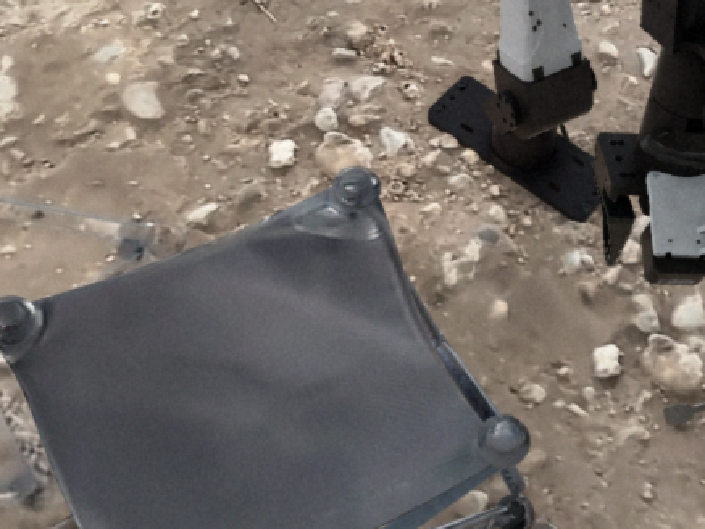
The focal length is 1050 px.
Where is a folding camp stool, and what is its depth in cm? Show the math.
Pixel: (270, 352)
Endpoints: (59, 490), (450, 344)
Size in pixels = √((450 - 59)² + (490 - 344)²) = 417 px
Physical size ≈ 30.2 cm
Distance = focal length × physical size / size in pixels = 1050 × 30.2 / 417 = 76.0 cm
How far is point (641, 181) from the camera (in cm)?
74.4
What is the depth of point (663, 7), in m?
0.648
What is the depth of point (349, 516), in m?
0.710
